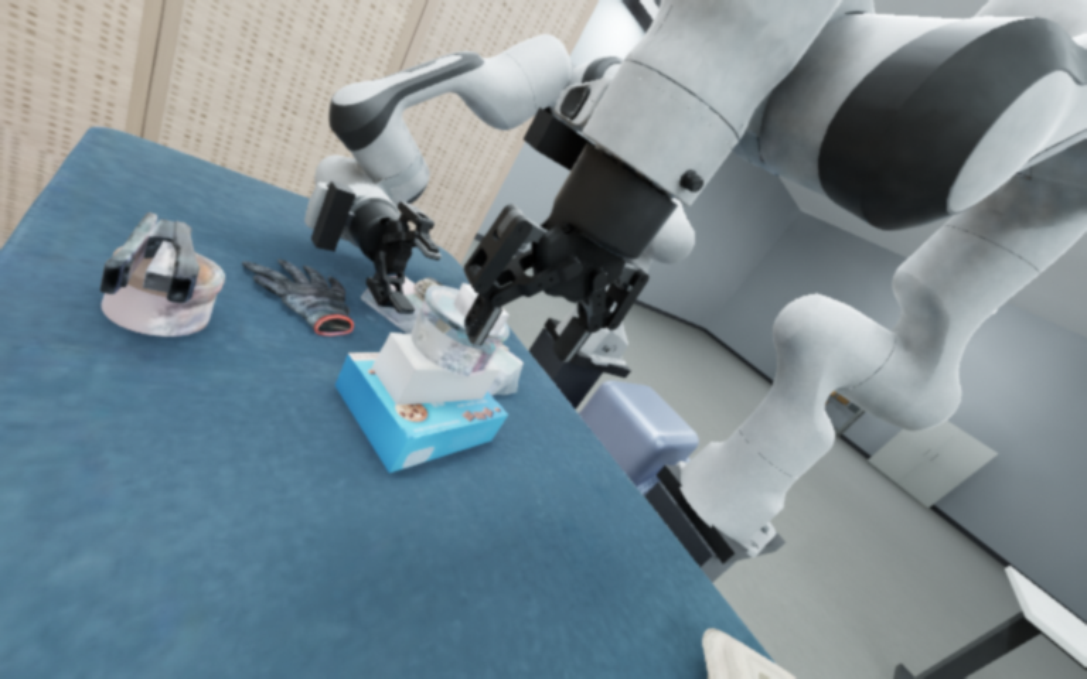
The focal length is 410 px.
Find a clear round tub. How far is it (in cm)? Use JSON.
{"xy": [467, 362], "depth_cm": 45.5}
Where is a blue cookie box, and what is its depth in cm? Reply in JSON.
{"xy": [413, 439], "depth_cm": 41.6}
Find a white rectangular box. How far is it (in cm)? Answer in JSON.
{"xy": [397, 354], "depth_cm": 44.5}
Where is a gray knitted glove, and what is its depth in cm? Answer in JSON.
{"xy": [319, 299], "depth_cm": 58.1}
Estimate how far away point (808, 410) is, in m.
0.59
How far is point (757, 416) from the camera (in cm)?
65.0
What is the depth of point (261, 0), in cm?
101.1
